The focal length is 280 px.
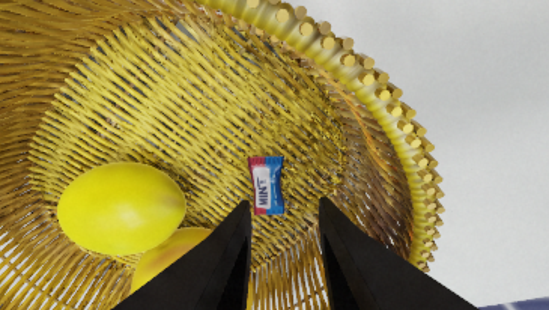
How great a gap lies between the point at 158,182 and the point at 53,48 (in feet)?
0.258

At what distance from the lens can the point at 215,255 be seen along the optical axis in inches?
2.74

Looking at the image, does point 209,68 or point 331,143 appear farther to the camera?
point 331,143

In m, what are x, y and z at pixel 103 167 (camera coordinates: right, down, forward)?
(-0.096, 0.007, 0.161)

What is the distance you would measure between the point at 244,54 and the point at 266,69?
0.048 feet

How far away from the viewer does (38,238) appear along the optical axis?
21.1 cm

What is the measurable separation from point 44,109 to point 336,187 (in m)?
0.186

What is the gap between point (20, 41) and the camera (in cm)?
11.7

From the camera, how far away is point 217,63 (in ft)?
0.512

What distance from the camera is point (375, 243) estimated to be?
7.1cm

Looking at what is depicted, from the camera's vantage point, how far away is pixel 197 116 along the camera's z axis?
0.562ft

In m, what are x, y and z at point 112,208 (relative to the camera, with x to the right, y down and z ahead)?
(-0.083, 0.028, 0.146)

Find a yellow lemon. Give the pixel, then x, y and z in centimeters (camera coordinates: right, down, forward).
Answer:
(124,200), at (-7.7, 2.4, 14.8)

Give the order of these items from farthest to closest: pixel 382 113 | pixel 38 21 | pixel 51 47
pixel 51 47
pixel 38 21
pixel 382 113

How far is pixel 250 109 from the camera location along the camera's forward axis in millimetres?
168

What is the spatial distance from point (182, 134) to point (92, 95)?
0.179ft

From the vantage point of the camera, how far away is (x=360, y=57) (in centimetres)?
7.8
